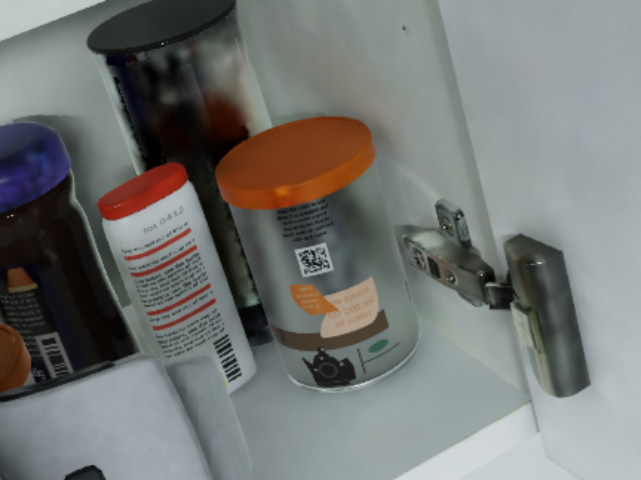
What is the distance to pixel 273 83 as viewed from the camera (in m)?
0.734

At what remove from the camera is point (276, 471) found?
60.7 cm

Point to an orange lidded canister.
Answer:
(330, 257)

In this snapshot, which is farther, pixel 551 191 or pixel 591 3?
pixel 551 191

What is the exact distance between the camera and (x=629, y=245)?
474mm

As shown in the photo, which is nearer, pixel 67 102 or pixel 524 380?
pixel 524 380

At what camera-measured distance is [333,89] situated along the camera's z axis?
0.657 m

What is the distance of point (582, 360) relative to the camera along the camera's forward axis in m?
0.538

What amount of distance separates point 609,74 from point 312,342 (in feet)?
0.799

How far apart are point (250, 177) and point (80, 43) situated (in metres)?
0.167

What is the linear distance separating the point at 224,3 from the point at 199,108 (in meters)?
0.055

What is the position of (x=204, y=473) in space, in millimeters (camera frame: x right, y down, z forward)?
(-31, 62, 356)

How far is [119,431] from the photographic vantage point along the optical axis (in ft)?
1.138

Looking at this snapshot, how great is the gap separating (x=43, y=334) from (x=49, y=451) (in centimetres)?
33.1

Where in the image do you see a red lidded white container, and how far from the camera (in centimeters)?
(172, 270), 63.5 centimeters

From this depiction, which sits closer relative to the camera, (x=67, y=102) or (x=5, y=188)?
(x=5, y=188)

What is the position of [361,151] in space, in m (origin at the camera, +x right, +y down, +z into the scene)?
(0.019, -0.040, 0.605)

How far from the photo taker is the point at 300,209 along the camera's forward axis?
1.967ft

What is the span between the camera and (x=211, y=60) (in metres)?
0.638
